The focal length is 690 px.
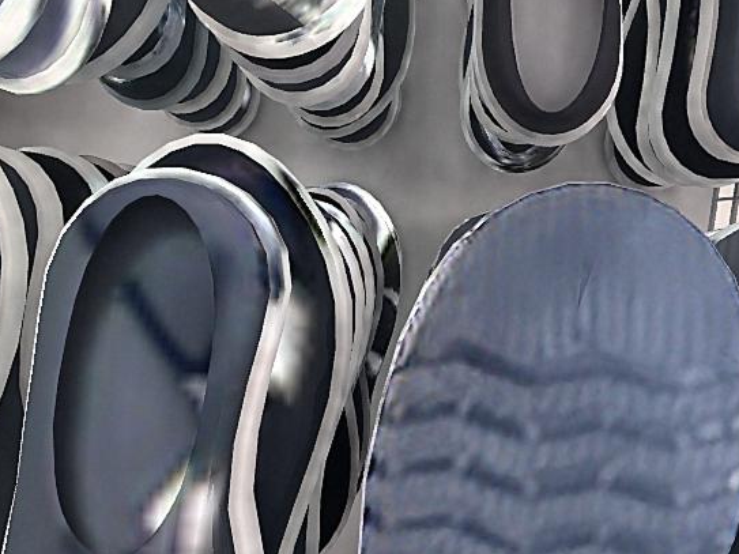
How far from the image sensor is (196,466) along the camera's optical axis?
0.686 ft

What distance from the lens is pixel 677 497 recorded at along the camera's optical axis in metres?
0.194

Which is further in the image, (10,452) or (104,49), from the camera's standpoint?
(104,49)

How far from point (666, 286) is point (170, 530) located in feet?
0.535

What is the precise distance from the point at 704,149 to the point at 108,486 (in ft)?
1.155

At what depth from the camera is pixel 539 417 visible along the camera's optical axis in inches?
7.84

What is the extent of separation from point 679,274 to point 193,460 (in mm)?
155

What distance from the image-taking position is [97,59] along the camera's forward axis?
1.200ft

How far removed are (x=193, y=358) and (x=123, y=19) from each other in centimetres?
22.0

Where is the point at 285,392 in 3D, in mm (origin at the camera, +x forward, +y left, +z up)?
(248, 30, -41)

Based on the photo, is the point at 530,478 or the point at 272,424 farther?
the point at 272,424

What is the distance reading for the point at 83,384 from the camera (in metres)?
0.227

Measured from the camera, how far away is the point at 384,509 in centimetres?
20.3

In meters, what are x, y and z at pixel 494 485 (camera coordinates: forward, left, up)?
(0.199, -0.036, -0.060)

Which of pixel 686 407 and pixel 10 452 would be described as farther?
pixel 10 452

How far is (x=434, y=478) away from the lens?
0.661 feet

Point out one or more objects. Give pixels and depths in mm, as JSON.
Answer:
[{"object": "dark slipper", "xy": [120, 305], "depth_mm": 226}, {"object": "upturned slipper", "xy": [589, 402], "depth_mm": 198}]

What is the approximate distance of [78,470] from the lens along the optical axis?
9.04 inches
